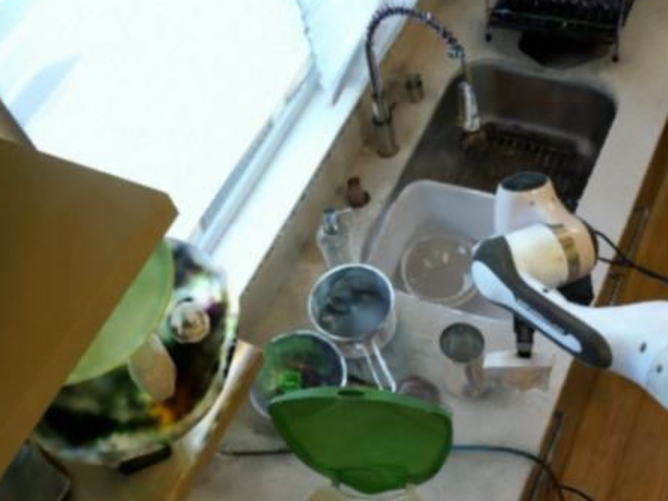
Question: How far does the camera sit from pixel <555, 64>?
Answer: 1.99 m

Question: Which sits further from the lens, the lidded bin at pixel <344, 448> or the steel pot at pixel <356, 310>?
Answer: The steel pot

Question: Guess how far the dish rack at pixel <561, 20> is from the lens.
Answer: 1.95 m

